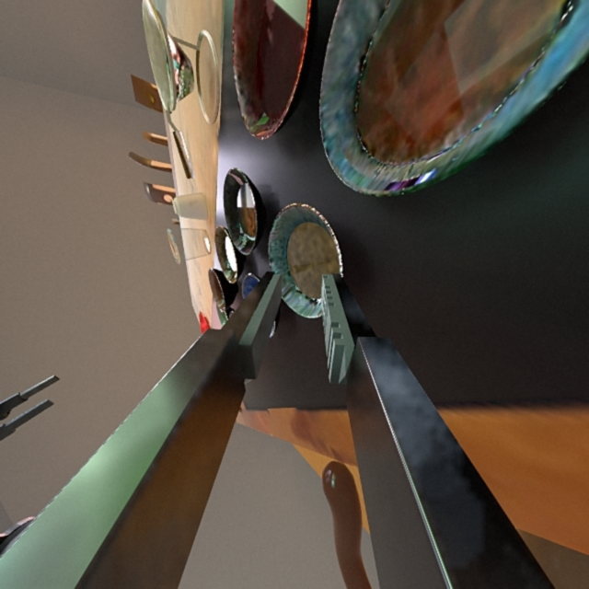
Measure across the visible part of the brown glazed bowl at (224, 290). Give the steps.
Physical size ≈ 6.8 cm
Edges: (218, 269), (230, 306)
Apparent size = √((230 - 218)² + (306 - 269)²) = 39 px
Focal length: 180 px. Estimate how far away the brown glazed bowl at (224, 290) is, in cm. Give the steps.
Distance = focal length × physical size / apparent size = 180 × 6.8 / 39 = 31.4 cm
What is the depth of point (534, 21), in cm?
4.8
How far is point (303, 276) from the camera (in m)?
0.156
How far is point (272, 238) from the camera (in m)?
0.158
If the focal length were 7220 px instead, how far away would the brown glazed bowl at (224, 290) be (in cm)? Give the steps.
Distance = focal length × physical size / apparent size = 7220 × 6.8 / 39 = 1258.9 cm
